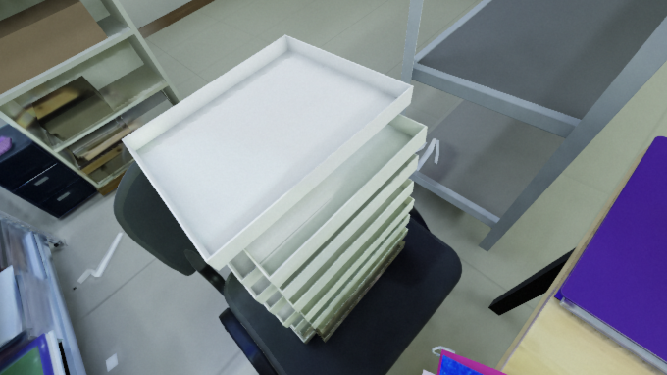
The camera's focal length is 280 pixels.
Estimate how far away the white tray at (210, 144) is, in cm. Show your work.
Actual size ≈ 31.6 cm
Edges: (167, 207), (340, 57)
Size in pixels = √((340 - 167)² + (207 - 57)²) = 229 px
Distance = focal length · actual size / size in pixels = 280 · 31.6 / 229 = 38.6 cm
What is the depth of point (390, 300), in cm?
59.3
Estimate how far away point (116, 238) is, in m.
1.388
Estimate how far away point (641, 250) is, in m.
0.323
